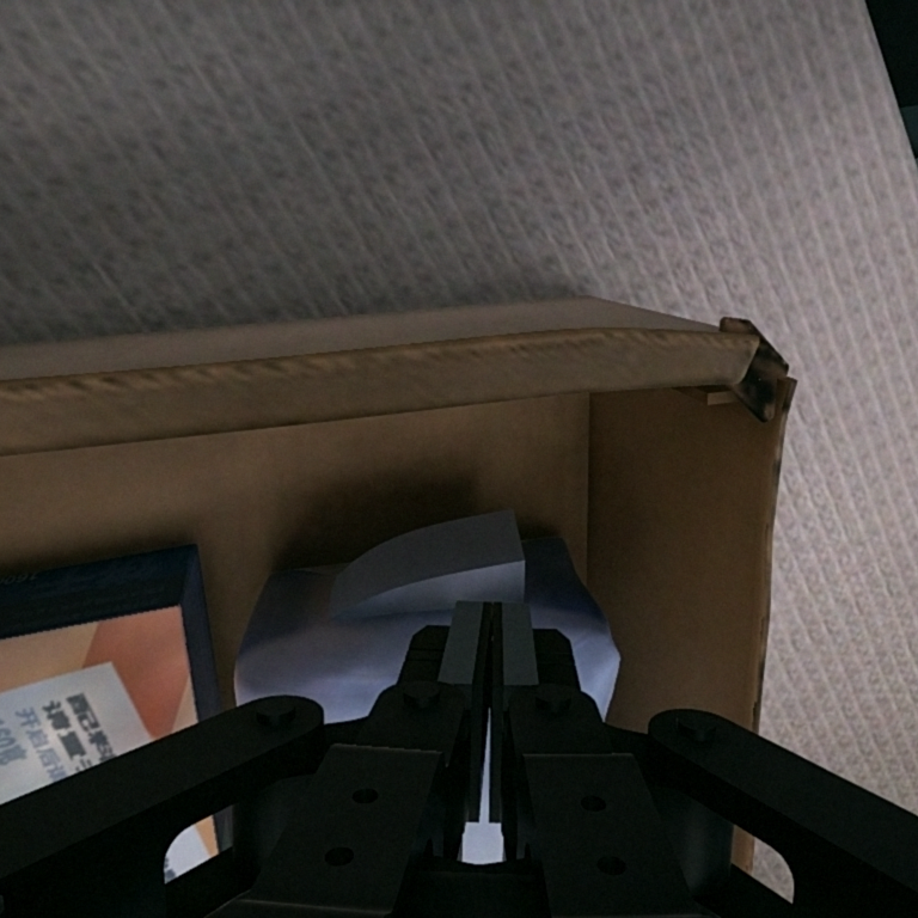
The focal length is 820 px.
left-right and up-down from the gripper axis to the spot at (906, 56) = 19 centimeters to the right; 18 centimeters up
fingertip approach offset of the spot at (906, 56) = 28 centimeters
the spot at (885, 22) relative to gripper = 18 centimeters to the right; 20 centimeters up; 28 centimeters forward
fingertip distance (the spot at (12, 546)) = 18 centimeters
